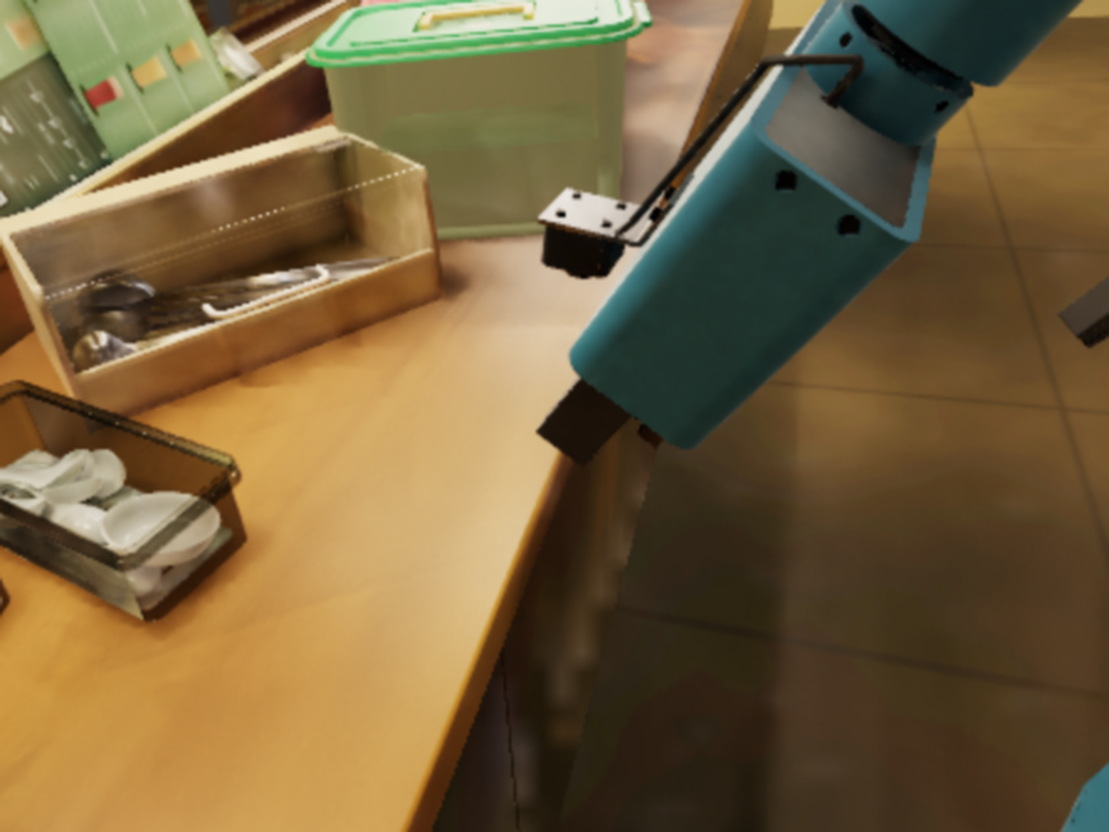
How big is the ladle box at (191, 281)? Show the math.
Real size ≈ 37.3 cm
Edge pixels: (34, 326), (434, 213)
Apparent size = √((434 − 34)² + (326 − 213)²) = 416 px
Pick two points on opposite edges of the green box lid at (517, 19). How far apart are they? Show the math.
Real size ≈ 34.9 cm
Edge pixels: (318, 38), (646, 8)
Apparent size = √((646 − 318)² + (38 − 8)²) = 329 px
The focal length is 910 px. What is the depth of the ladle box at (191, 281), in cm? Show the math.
Depth = focal length × real size / apparent size = 910 × 37.3 / 416 = 81.6 cm
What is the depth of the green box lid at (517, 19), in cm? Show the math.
Depth = focal length × real size / apparent size = 910 × 34.9 / 329 = 96.5 cm
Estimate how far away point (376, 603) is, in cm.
58.4
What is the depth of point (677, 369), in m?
0.244
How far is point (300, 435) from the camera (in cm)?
75.1
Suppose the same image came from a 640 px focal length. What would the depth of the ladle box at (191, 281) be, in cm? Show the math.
Depth = focal length × real size / apparent size = 640 × 37.3 / 416 = 57.4 cm
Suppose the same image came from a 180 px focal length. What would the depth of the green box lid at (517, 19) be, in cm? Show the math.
Depth = focal length × real size / apparent size = 180 × 34.9 / 329 = 19.1 cm
